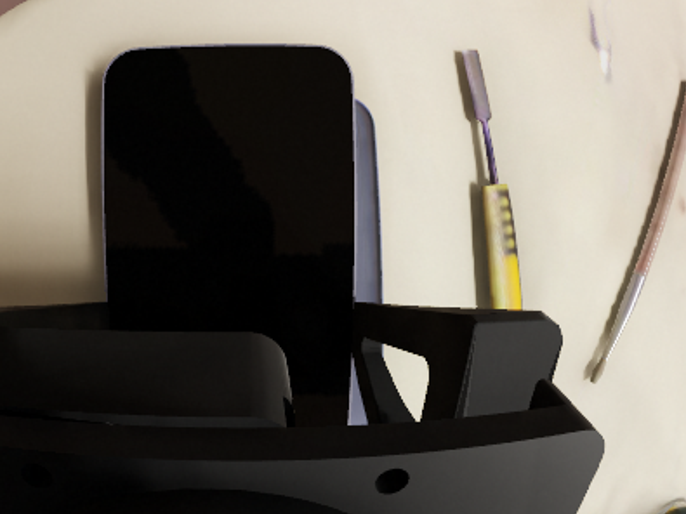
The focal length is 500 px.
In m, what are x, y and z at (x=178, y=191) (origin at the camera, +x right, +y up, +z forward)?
(-0.048, 0.020, 0.143)

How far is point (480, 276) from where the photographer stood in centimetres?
18.4

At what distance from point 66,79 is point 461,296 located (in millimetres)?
160

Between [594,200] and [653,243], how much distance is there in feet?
0.117

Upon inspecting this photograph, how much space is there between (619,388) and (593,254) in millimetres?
65

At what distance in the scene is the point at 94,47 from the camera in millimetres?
147

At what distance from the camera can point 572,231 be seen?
191mm

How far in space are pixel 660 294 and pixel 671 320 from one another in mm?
16

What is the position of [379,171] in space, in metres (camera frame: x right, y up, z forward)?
(0.013, 0.029, 0.172)

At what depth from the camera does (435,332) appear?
97 millimetres

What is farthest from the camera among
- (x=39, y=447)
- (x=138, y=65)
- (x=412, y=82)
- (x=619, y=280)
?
(x=619, y=280)

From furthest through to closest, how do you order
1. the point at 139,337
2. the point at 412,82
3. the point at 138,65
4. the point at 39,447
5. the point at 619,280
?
the point at 619,280, the point at 412,82, the point at 138,65, the point at 139,337, the point at 39,447

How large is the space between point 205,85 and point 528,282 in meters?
0.136

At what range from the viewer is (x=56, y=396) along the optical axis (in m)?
0.056

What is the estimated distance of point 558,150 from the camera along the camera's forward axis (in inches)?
7.32

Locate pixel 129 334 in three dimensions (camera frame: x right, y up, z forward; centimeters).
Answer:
(-3.1, -1.2, 6.9)

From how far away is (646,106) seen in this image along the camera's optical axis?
0.195 metres

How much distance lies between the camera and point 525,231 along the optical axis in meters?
0.186

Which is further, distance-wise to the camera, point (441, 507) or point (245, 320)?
point (245, 320)

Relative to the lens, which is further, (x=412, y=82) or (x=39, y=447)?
(x=412, y=82)

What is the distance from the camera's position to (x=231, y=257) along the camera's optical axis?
0.148m

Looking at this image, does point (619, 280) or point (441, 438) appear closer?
point (441, 438)
